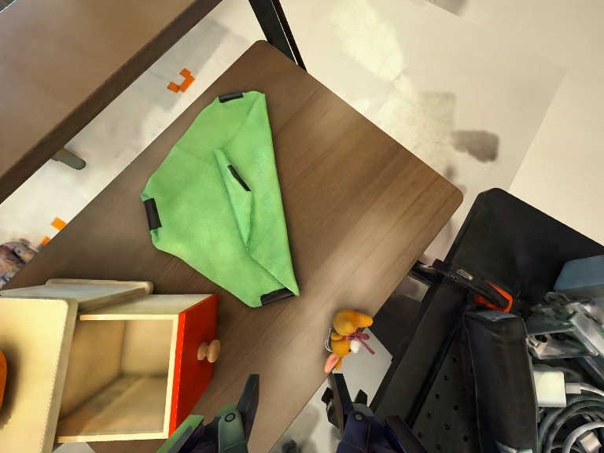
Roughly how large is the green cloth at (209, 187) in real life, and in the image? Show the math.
True size ≈ 28.6 cm
Opposite edges: (197, 116), (228, 290)
Size in pixels = √((228 - 197)² + (290 - 116)²) = 177 px
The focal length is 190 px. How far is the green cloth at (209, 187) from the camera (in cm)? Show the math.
Depth = focal length × true size / size in pixels = 190 × 28.6 / 177 = 30.7 cm
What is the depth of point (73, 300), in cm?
18.6
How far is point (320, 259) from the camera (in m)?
0.293
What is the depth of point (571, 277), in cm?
25.9
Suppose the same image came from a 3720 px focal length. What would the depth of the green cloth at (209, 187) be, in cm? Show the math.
Depth = focal length × true size / size in pixels = 3720 × 28.6 / 177 = 601.1 cm
